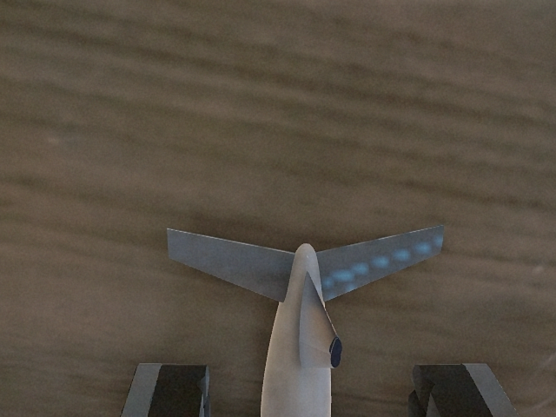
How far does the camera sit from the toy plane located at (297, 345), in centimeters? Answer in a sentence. The range from the camera to the toy plane located at (297, 345) is 9.8cm.
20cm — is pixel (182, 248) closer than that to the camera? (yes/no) Yes.
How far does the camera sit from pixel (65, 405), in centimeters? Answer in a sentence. Pixel (65, 405) sits 13.1cm from the camera.
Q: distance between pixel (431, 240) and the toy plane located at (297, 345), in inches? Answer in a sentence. Measured point to point, pixel (431, 240) and the toy plane located at (297, 345) are 1.2in apart.
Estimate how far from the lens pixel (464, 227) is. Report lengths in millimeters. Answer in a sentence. The z-distance from the camera to pixel (464, 227) is 120mm.
